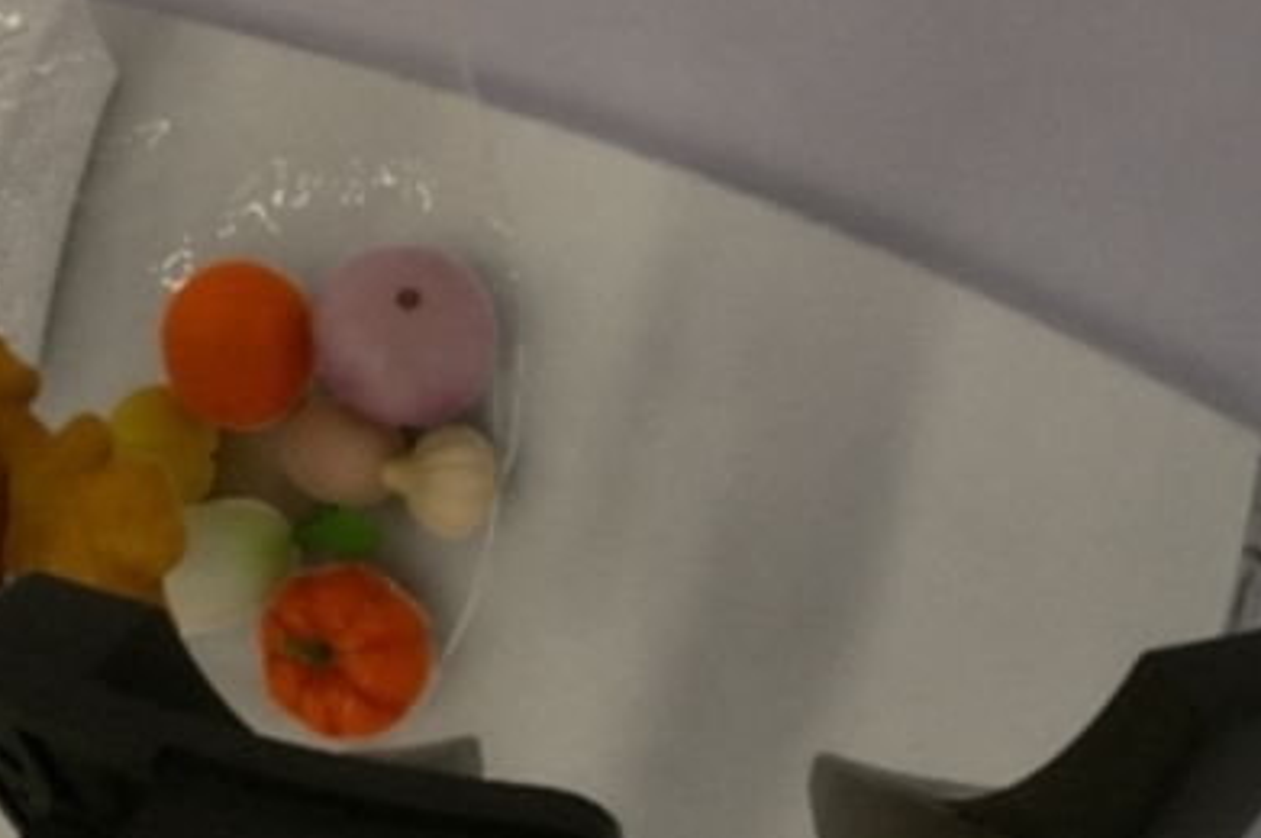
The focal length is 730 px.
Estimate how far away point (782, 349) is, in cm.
33.0
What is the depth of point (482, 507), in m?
0.278
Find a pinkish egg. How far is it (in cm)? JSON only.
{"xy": [314, 443], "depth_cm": 27.2}
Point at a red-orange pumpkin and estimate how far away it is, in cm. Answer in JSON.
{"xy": [349, 630], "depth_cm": 24.9}
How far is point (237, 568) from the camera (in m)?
0.256
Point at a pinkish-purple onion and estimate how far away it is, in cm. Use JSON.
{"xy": [398, 311], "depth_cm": 27.1}
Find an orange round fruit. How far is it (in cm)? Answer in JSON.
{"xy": [262, 343], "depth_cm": 26.5}
